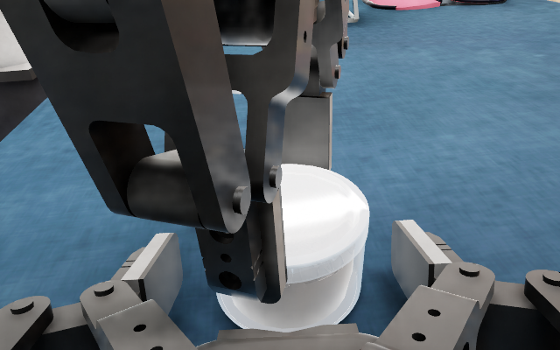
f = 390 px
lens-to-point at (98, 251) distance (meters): 0.18
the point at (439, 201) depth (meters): 0.20
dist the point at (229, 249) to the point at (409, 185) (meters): 0.14
